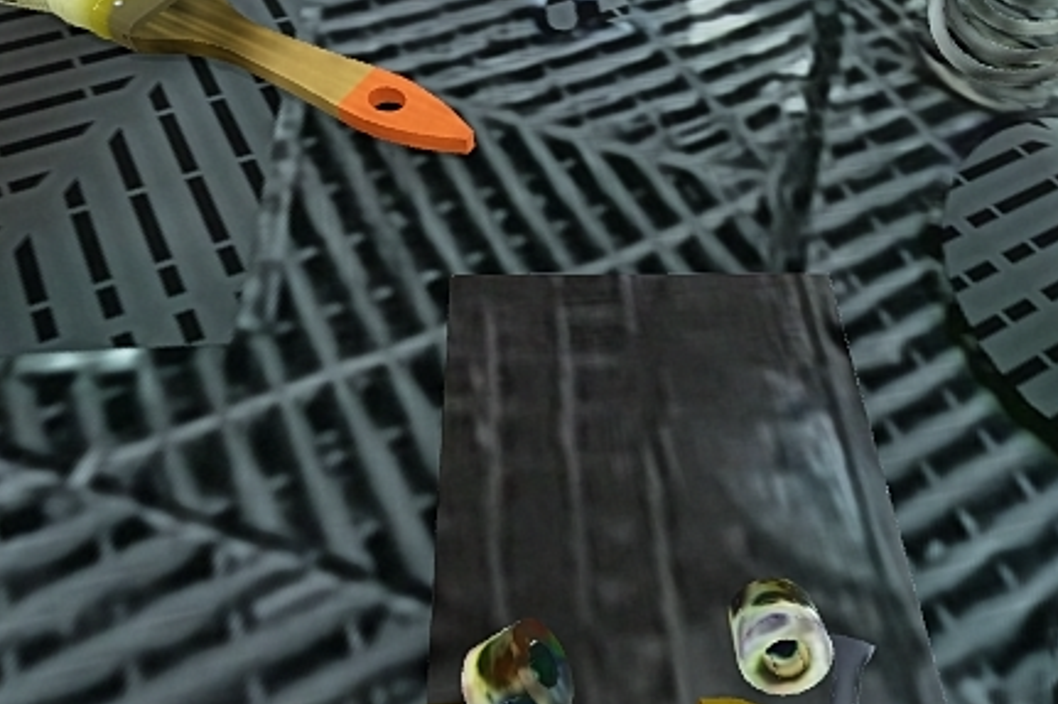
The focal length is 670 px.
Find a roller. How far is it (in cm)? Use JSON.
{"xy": [757, 612], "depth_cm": 12.9}
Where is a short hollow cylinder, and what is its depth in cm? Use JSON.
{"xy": [526, 695], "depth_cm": 11.7}
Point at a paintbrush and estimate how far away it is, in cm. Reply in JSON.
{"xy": [141, 6], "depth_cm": 21.1}
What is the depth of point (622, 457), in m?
0.160
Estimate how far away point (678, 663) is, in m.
0.140
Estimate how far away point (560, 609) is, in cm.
14.3
